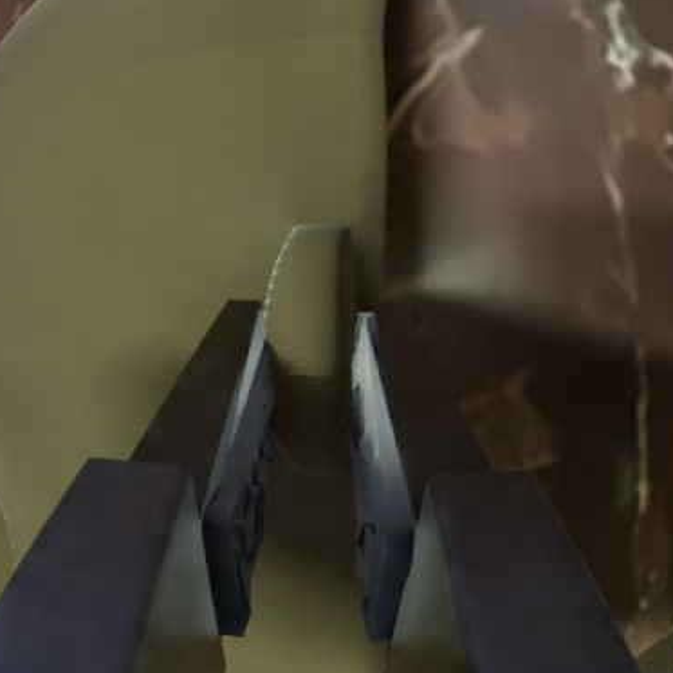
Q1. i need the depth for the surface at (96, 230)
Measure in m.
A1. Roughly 0.097m.

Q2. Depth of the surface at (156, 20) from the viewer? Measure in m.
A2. 0.099m or so.

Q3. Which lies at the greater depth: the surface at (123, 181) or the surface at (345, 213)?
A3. The surface at (123, 181).

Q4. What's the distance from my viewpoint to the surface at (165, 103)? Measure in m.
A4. About 0.091m from the camera.

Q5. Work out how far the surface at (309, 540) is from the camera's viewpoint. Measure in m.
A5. 0.101m from the camera.

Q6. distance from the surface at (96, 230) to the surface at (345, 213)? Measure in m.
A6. My estimate is 0.054m.

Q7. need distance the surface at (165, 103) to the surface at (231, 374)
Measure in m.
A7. approx 0.066m

